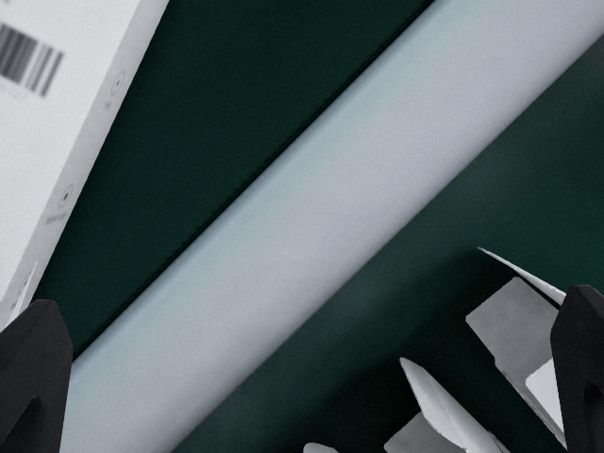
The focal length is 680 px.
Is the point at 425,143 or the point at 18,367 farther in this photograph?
the point at 425,143

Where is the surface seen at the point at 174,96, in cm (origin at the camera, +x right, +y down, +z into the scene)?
(-4.1, -4.2, 21.9)

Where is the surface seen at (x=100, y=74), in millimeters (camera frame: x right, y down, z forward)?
(-56, -42, 189)

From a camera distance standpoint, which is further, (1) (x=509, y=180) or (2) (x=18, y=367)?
(1) (x=509, y=180)

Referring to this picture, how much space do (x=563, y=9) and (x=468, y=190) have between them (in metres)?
0.060

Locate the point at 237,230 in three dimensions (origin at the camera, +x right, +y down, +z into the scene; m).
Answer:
(-0.020, 0.001, 0.211)

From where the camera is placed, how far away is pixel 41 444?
4.12 inches

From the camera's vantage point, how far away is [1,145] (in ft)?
0.628

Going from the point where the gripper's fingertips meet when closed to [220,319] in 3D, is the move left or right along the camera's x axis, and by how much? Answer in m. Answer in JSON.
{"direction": "left", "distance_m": 0.027}

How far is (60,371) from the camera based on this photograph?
11.3 centimetres

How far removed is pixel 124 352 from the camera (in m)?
0.216

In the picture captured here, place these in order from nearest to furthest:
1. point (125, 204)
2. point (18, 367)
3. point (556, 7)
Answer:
point (18, 367) → point (556, 7) → point (125, 204)

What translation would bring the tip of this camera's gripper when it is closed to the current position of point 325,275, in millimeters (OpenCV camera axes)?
(6, 0, 99)

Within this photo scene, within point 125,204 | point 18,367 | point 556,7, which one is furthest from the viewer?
point 125,204

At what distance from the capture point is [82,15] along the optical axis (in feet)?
0.614

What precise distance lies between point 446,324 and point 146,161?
0.360 feet

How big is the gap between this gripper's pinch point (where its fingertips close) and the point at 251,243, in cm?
10.0

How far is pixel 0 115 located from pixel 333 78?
10.0 centimetres

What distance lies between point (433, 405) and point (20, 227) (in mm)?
125

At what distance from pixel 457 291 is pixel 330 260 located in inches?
1.62

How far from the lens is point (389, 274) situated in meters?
0.214

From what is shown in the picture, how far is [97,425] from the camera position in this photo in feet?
0.717

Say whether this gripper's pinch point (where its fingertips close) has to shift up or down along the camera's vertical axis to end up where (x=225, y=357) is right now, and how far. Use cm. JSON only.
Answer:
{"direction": "down", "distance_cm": 2.7}

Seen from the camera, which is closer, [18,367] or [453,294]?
[18,367]

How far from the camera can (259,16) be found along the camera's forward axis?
21.6cm

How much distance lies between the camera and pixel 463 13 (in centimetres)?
20.3
